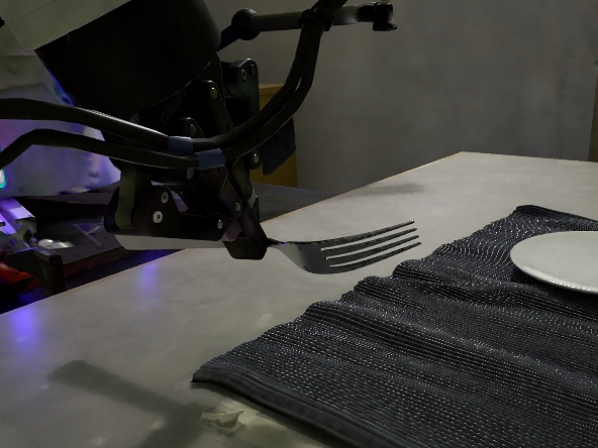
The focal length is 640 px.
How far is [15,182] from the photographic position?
2.143 ft

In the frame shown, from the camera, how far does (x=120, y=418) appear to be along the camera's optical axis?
32.2cm

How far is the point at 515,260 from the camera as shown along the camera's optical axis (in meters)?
0.473

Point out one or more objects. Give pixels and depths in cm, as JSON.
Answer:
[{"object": "fork", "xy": [301, 257], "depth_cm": 34.4}, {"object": "white plate", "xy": [547, 252], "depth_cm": 50.3}]

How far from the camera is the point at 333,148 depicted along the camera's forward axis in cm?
223.8

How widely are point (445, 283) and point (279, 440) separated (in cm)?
21.0

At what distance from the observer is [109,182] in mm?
695

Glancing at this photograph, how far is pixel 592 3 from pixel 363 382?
1580 millimetres

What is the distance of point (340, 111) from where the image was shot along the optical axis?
2.180 meters

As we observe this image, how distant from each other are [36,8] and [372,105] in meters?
1.966

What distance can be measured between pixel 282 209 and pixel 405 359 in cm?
45.0

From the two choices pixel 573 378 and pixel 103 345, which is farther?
pixel 103 345

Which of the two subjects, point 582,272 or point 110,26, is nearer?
point 110,26

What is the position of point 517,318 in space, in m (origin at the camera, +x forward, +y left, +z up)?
(0.402, -0.138, -0.059)

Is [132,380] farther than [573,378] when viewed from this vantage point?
Yes

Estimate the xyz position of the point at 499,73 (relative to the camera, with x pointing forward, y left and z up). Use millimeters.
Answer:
(1794, -564, 424)

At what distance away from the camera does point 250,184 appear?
1.134 feet

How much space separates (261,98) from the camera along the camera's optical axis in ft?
7.055
